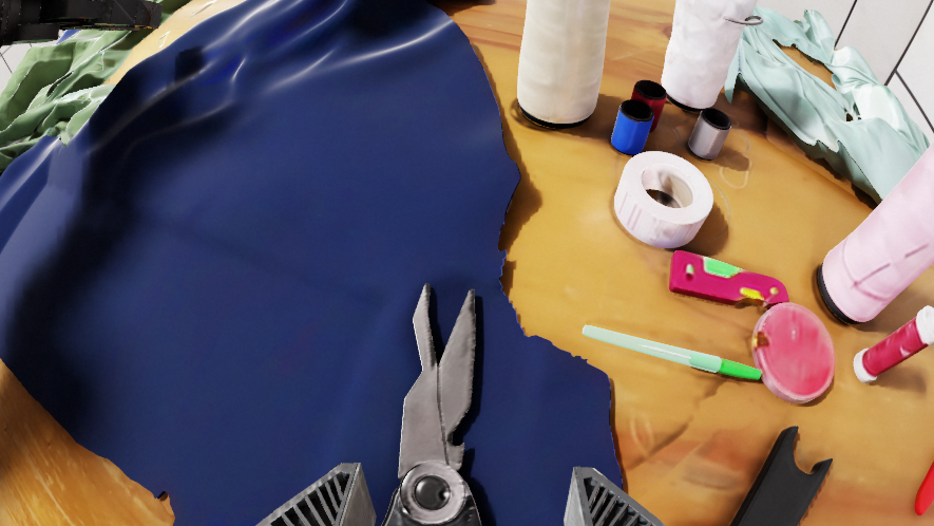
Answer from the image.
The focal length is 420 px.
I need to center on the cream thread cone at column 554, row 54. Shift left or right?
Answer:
right
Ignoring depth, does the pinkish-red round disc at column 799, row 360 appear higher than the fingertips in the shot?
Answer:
yes
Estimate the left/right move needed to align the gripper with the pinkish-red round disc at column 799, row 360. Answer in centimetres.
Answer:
15.8 centimetres to the right
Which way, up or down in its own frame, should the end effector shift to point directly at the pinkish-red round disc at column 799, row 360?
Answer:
down
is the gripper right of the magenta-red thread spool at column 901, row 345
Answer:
no
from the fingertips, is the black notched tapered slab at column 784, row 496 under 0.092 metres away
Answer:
no
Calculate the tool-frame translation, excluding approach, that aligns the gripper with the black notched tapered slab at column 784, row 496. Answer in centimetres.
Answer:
13.1 centimetres to the right, 5.3 centimetres down
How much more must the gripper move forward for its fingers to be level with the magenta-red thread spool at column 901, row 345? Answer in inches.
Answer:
1.4 inches
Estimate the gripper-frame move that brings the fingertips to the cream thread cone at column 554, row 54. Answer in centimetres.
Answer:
3.8 centimetres to the right, 12.2 centimetres up, 17.6 centimetres forward
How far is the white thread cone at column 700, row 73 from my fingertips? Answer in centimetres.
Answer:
28.2 centimetres
